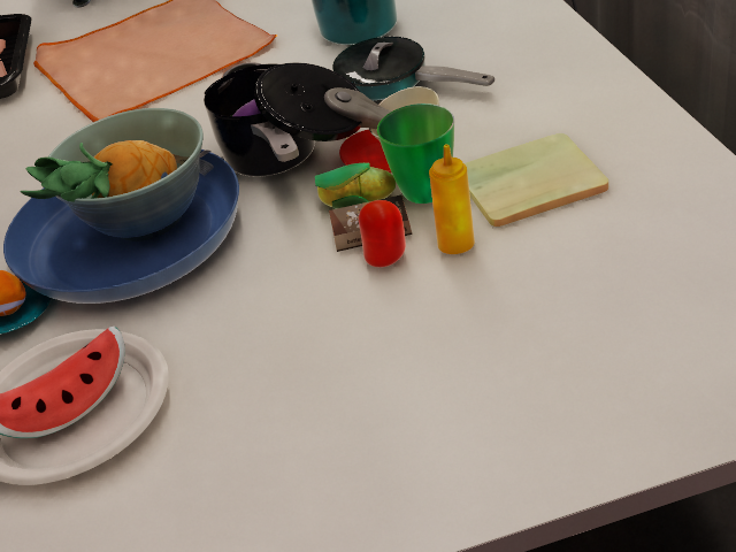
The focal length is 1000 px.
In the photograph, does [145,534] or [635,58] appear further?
[635,58]

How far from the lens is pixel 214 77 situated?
4.336 ft

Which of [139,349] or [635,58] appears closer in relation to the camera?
[139,349]

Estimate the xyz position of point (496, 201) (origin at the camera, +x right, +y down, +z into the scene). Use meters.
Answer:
(0.127, -0.074, 0.995)

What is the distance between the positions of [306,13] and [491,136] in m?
0.449

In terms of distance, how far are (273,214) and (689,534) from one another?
91.2 cm

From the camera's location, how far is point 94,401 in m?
0.860

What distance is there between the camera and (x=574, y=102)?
1.128 m

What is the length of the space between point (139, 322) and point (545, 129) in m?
0.482

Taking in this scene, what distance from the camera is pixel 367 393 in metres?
0.838

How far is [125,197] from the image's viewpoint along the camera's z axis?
3.150 ft

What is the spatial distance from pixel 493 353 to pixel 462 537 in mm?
185

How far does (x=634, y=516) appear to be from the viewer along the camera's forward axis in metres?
1.601

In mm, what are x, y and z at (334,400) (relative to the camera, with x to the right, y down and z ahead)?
(-28, 104, 838)

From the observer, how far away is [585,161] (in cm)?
102.2

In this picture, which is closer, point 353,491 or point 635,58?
point 353,491

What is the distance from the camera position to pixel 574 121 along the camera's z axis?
1100 mm
